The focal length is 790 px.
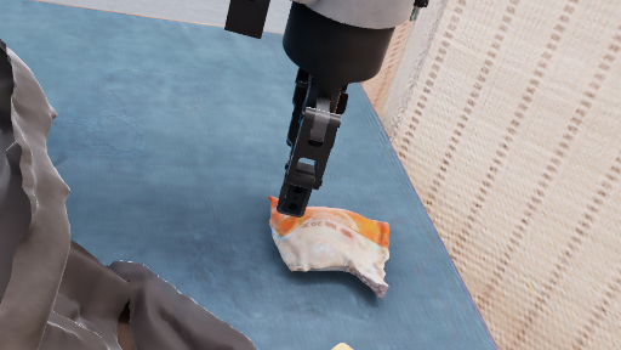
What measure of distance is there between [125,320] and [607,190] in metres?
0.465

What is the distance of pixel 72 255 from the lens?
0.519 metres

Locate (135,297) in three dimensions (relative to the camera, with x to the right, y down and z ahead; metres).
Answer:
(-0.124, 0.086, 0.562)

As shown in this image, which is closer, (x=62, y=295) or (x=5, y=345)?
(x=5, y=345)

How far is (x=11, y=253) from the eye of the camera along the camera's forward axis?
279 mm

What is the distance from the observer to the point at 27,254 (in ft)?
0.747

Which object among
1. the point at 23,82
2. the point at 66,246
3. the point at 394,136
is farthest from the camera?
the point at 394,136

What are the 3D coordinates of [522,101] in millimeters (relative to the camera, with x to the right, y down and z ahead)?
(221, -77, 827)

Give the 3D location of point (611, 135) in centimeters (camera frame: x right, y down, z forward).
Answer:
(28.4, -3.7, 74.6)

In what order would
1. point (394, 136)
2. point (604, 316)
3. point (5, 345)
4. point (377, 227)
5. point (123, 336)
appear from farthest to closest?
1. point (394, 136)
2. point (604, 316)
3. point (377, 227)
4. point (123, 336)
5. point (5, 345)

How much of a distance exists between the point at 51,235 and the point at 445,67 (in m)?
0.730

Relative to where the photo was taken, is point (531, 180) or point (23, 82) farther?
point (531, 180)

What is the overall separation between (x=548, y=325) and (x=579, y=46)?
0.949 feet

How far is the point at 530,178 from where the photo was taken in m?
0.830

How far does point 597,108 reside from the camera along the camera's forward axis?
0.755m

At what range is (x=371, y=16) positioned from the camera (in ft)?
1.692

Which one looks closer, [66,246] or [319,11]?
[66,246]

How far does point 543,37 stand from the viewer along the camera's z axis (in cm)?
79.7

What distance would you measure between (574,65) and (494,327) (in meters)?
0.309

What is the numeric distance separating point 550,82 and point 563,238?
6.26 inches

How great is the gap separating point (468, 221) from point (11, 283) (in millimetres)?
741

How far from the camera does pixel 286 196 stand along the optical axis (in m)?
0.588

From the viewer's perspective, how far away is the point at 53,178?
0.847 feet
